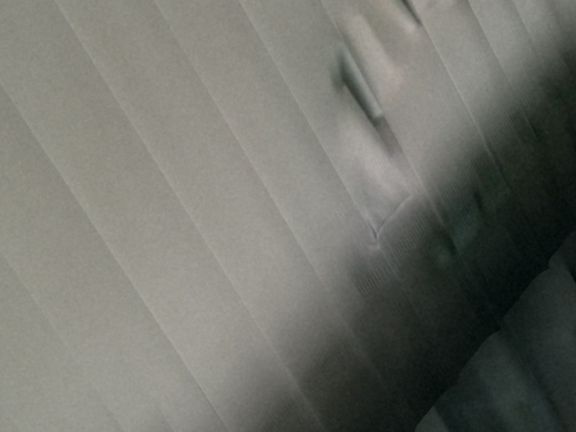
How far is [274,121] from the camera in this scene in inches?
105.53

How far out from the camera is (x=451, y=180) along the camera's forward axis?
293.4cm

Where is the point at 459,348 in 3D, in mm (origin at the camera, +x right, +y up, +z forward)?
(270, -209, 2974)

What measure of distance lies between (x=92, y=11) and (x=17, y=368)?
0.476 m

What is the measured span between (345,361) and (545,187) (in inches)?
20.11

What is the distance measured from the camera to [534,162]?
120.54 inches

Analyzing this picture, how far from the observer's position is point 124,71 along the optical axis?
2497 mm

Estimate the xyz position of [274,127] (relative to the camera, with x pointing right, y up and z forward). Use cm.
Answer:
(-2.0, 12.6, 268.1)

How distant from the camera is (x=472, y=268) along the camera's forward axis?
9.766 feet

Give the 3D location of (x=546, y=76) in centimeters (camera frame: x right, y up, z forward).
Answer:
(42.2, 22.7, 305.7)

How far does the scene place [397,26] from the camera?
9.291 feet

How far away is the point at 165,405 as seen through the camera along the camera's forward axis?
8.480 feet

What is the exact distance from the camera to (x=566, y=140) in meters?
3.113

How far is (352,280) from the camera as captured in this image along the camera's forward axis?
2806 millimetres

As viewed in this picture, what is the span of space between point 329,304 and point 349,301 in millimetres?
51
